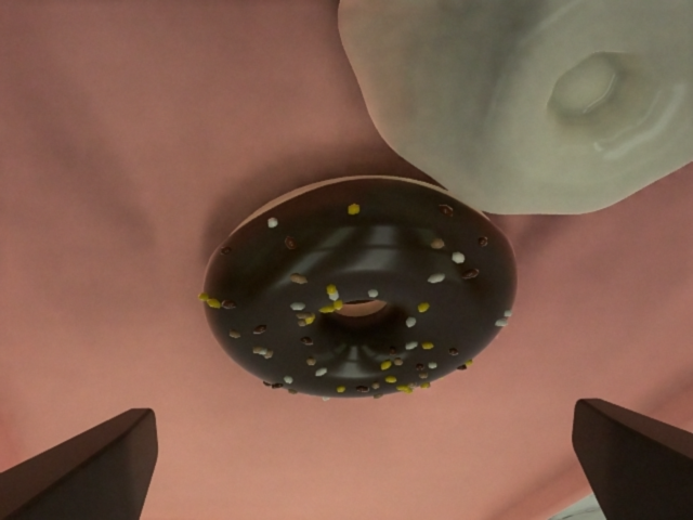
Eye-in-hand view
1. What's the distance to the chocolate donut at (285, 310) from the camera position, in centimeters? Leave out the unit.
10.7
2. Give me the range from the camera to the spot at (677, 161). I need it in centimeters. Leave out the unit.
7.3
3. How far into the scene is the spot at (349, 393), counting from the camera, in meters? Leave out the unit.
0.133
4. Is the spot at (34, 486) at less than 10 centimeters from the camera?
Yes
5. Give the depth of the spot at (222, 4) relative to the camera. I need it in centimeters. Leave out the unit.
8.4
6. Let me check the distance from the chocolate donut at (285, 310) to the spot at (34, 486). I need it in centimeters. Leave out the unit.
5.0
